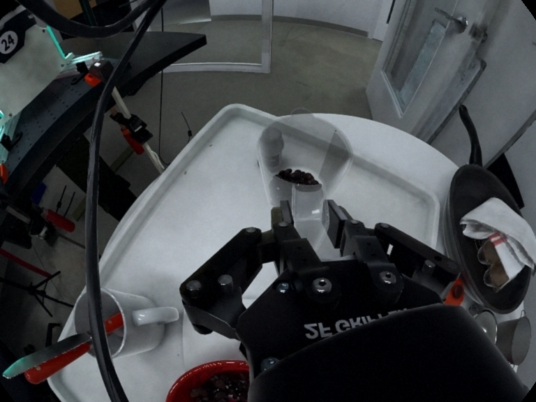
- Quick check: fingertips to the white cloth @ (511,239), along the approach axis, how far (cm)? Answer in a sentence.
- Measured along the approach axis, the fingertips are short of the white cloth @ (511,239) by 1.5 cm.
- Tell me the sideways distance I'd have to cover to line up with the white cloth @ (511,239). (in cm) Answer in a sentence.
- The horizontal offset in the image from the tool tip to the white cloth @ (511,239) is 40.8 cm right.
